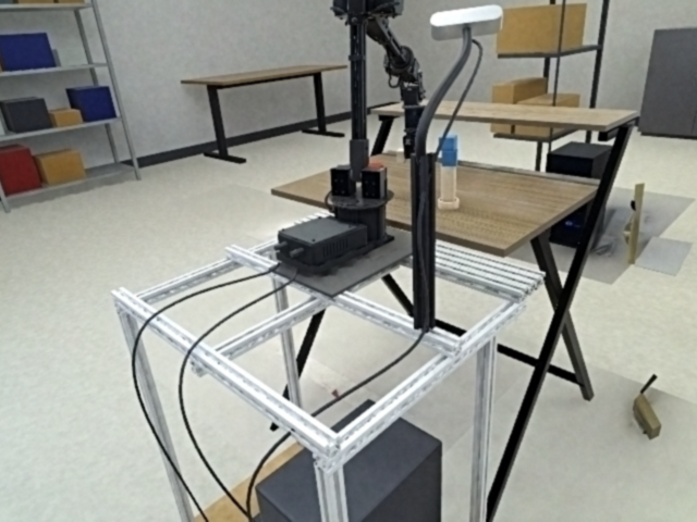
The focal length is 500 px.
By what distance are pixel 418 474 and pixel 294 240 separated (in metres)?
0.402

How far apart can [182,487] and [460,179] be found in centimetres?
89.9

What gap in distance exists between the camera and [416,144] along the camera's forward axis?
527 mm

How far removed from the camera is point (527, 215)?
957mm

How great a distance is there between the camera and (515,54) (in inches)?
94.28

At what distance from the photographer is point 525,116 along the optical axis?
116.4 centimetres

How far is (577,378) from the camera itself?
139.9 cm

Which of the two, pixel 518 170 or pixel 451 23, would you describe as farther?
pixel 518 170

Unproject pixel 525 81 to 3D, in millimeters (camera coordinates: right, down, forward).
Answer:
(935, -952, 2625)

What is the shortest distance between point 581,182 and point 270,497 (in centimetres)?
90.5

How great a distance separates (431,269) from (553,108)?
86.7 cm

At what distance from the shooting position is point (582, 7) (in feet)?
7.944

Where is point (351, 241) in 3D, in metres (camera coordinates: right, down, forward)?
(0.004, -0.031, 0.807)

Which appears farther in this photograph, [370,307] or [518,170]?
[518,170]

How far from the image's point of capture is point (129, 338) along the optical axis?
0.818 m

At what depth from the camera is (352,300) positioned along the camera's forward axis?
71.3 cm

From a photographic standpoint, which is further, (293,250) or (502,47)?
(502,47)
